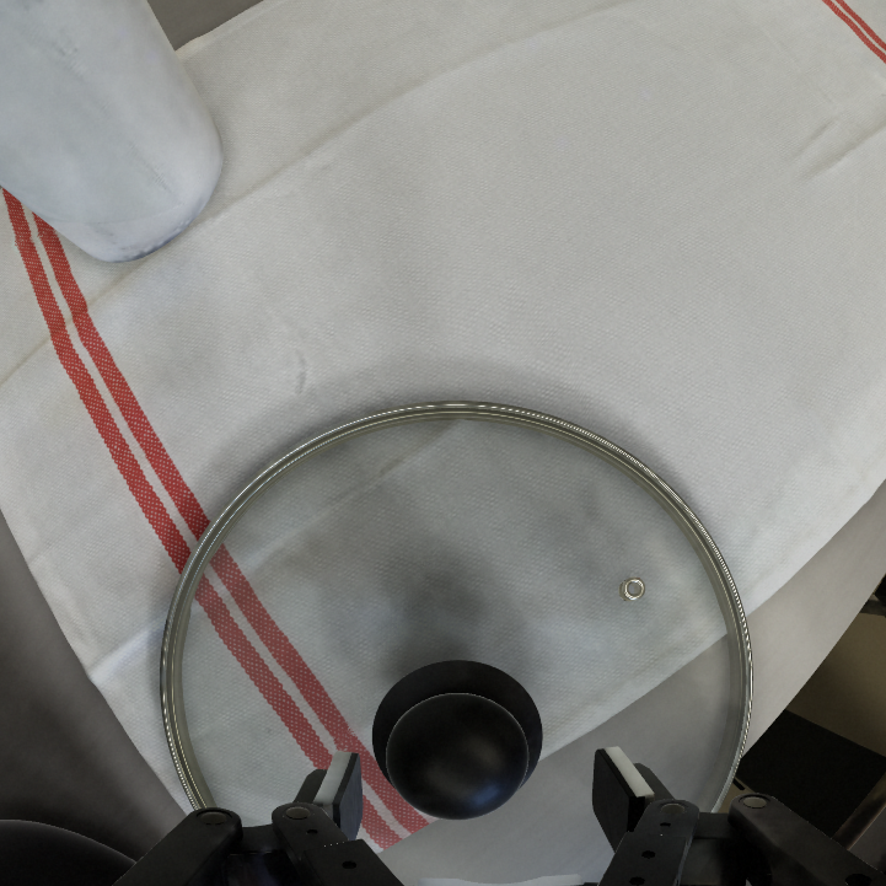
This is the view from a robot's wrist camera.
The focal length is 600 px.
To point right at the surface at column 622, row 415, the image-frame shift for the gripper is up.
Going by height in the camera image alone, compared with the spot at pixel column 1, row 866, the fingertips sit higher.
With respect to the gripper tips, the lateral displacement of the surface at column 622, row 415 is 61mm to the right.
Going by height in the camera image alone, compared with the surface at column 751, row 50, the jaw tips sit lower.
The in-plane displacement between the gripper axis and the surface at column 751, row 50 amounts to 163mm to the right and 336mm up.
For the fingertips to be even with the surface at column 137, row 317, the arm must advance 67mm.
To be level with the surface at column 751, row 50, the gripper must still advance 70mm.
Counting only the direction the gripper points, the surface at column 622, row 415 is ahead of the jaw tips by 69mm.
